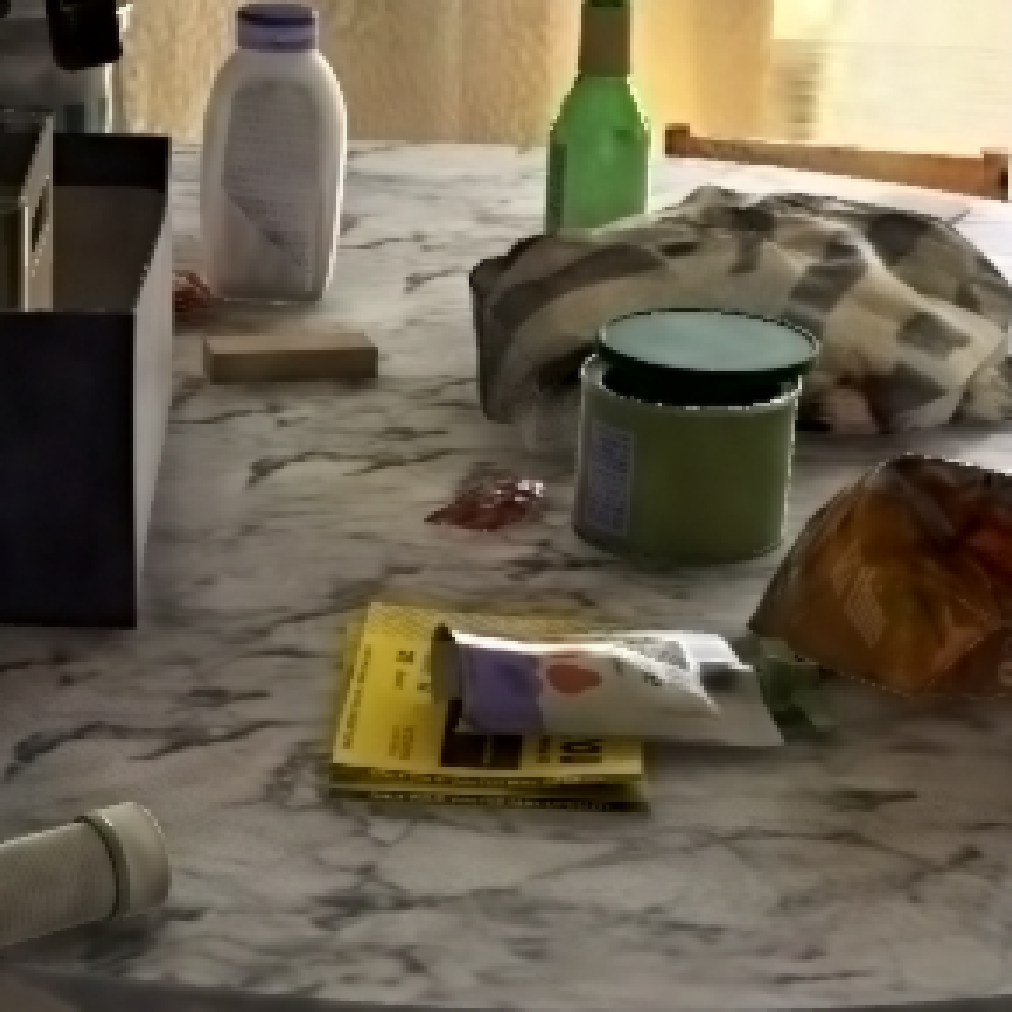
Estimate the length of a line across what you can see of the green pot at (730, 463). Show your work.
Real size ~ 8.1 cm
Edge pixels: (577, 453), (787, 478)
Size in pixels = sqrt((787 - 577)**2 + (478 - 453)**2) = 211 px
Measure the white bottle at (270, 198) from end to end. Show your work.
Real size ~ 11.7 cm
Edge pixels: (266, 300), (277, 53)
Size in pixels = sqrt((277 - 266)**2 + (300 - 53)**2) = 247 px
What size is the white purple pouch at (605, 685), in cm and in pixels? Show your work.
Real size ~ 11.3 cm
Edge pixels: (431, 680), (762, 690)
Size in pixels = sqrt((762 - 431)**2 + (690 - 680)**2) = 331 px
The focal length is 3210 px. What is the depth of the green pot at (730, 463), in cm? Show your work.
Depth = focal length * real size / size in pixels = 3210 * 8.1 / 211 = 123.2 cm
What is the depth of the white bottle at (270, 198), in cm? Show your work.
Depth = focal length * real size / size in pixels = 3210 * 11.7 / 247 = 152.1 cm
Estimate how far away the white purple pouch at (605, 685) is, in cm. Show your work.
Depth = focal length * real size / size in pixels = 3210 * 11.3 / 331 = 109.6 cm
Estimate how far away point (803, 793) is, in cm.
104.5
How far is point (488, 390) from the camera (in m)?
1.383
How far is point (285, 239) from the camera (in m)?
1.527
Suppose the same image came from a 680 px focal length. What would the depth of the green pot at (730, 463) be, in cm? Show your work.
Depth = focal length * real size / size in pixels = 680 * 8.1 / 211 = 26.1 cm
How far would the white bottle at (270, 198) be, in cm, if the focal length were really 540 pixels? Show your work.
Depth = focal length * real size / size in pixels = 540 * 11.7 / 247 = 25.6 cm
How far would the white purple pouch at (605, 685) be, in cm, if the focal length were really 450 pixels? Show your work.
Depth = focal length * real size / size in pixels = 450 * 11.3 / 331 = 15.4 cm
